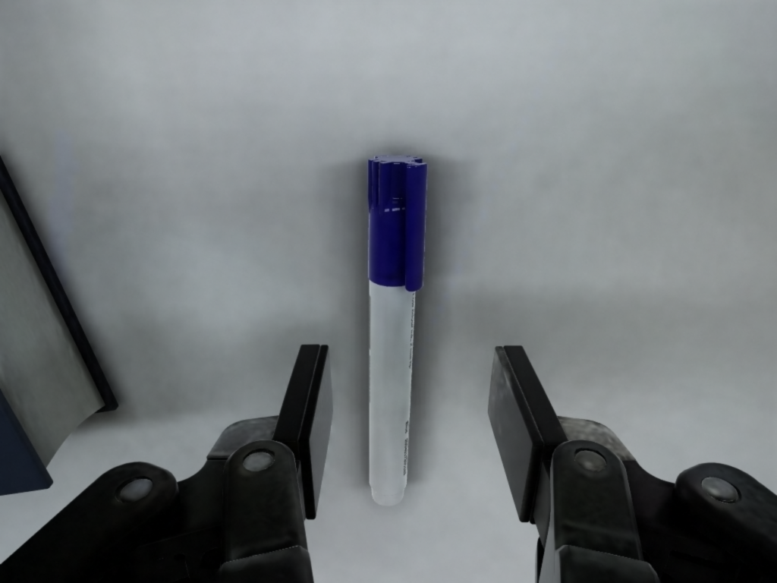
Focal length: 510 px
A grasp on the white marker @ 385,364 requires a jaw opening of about 0.014 m.
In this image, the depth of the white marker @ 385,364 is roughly 0.167 m.
